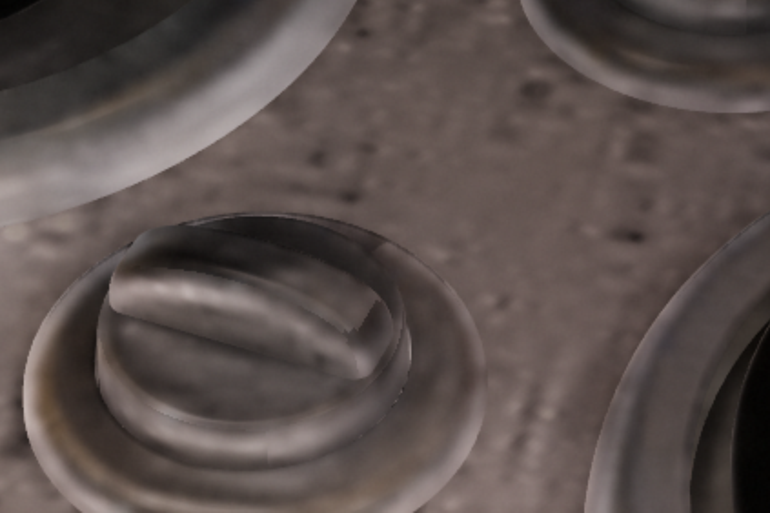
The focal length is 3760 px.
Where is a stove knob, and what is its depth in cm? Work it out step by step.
Location: (228, 368)
Opposite edges: (96, 343), (409, 343)
Size in the image = 409 − 96 = 313 px
Actual size ≈ 3.6 cm
Depth = focal length × actual size ÷ size in the image = 3760 × 3.6 ÷ 313 = 43.2 cm
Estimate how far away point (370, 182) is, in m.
0.473
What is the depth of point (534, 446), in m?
0.437
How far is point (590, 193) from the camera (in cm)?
47.0
